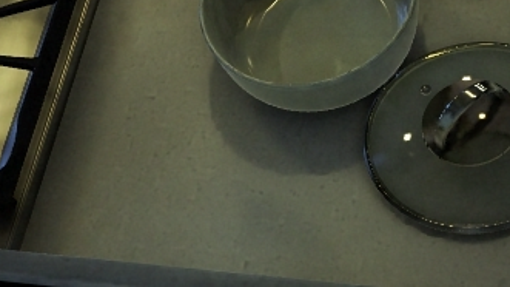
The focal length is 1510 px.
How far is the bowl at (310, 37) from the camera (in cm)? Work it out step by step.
Real size: about 18.0 cm
Opposite edges: (199, 16), (417, 16)
Apparent size = 417 - 199 = 218 px
Depth = focal length * real size / apparent size = 1510 * 18.0 / 218 = 124.7 cm
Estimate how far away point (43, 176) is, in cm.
125.1
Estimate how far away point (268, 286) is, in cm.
103.3
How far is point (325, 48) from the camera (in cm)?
125.8
